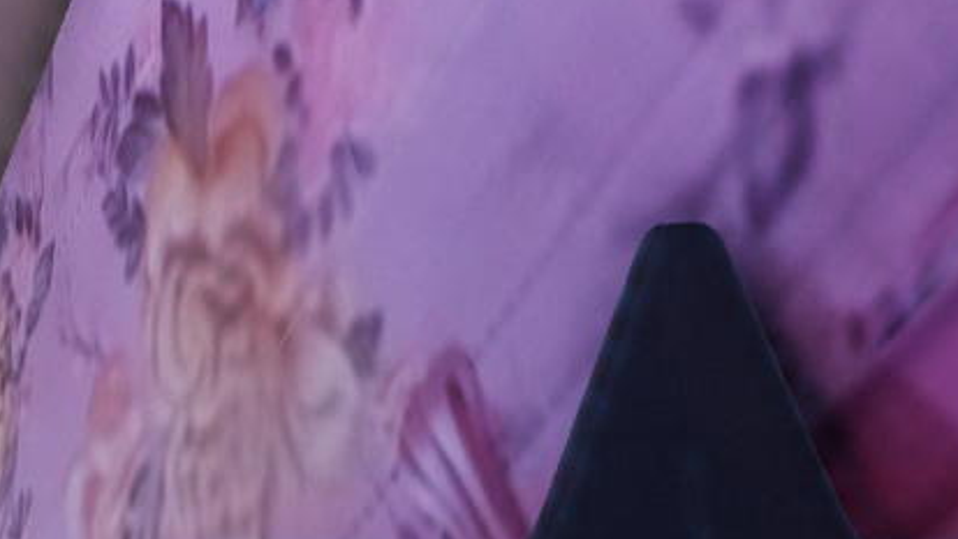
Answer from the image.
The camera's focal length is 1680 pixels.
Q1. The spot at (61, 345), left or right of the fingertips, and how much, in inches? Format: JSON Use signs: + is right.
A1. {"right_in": -3.2}

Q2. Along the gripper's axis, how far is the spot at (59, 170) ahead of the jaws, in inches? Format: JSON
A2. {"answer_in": 3.4}

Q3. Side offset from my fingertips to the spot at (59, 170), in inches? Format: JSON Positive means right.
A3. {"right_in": -3.3}

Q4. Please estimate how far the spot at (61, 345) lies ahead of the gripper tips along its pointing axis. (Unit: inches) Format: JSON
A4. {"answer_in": 2.6}

